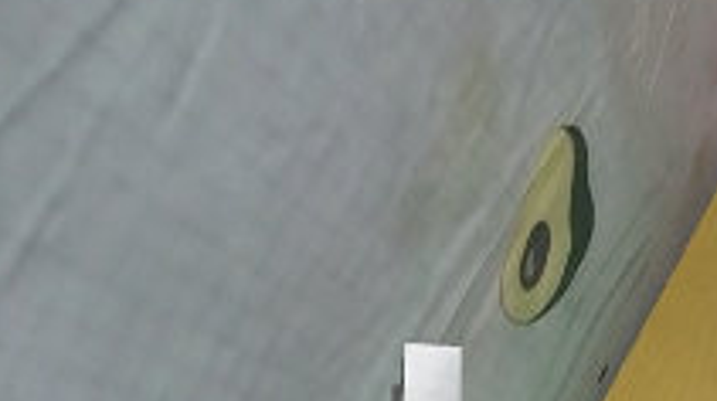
From where the picture was taken, the spot at pixel (572,334) is about 0.50 m away.
From where the picture was taken, the spot at pixel (22,307) is about 0.24 m away.
From where the picture was taken, the spot at pixel (647,355) is about 0.56 m away.
From where the picture was taken, the spot at pixel (582,385) is about 0.53 m away.
From where the picture was taken, the spot at pixel (382,310) is about 0.37 m away.
From where the picture was taken, the spot at pixel (300,300) is about 0.32 m away.
